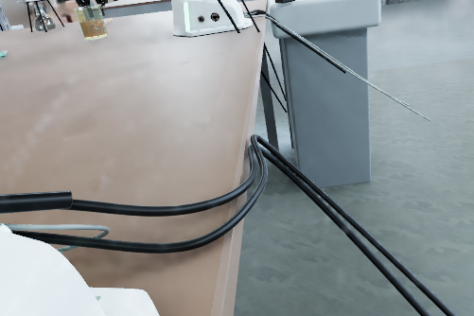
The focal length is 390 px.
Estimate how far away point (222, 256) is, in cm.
25.5
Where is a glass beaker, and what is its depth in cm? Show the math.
Position in the image: (86, 21)
Edges: (79, 25), (103, 19)
Apparent size = √((103 - 79)² + (25 - 19)²) = 25 px
Actual size ≈ 6.9 cm
Distance = focal length · actual size / apparent size = 390 · 6.9 / 25 = 107.6 cm
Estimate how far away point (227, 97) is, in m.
0.55
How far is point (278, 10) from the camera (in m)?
1.35
